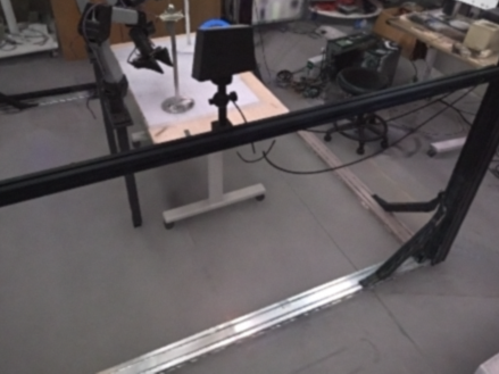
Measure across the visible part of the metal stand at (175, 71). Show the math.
True size ≈ 44.3 cm
Edges: (170, 4), (179, 113)
Size in the image = sqrt((179 - 170)^2 + (113 - 4)^2) = 109 px
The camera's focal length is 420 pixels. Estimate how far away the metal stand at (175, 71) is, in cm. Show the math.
Depth = focal length * true size / size in the image = 420 * 44.3 / 109 = 170.7 cm
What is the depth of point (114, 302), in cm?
174.7
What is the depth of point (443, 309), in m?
1.736
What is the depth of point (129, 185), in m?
1.922
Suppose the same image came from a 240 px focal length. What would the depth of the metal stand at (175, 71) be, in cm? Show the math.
Depth = focal length * true size / size in the image = 240 * 44.3 / 109 = 97.5 cm
